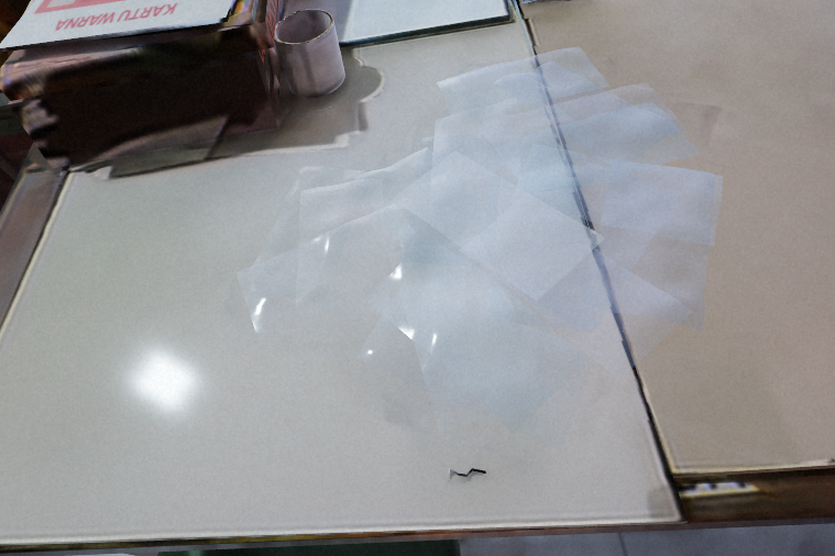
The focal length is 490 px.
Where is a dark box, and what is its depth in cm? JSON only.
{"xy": [253, 82], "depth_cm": 44.1}
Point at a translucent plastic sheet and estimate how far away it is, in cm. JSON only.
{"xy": [547, 248], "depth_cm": 33.4}
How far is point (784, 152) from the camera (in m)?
0.37
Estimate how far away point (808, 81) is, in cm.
40.0
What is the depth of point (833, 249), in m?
0.32
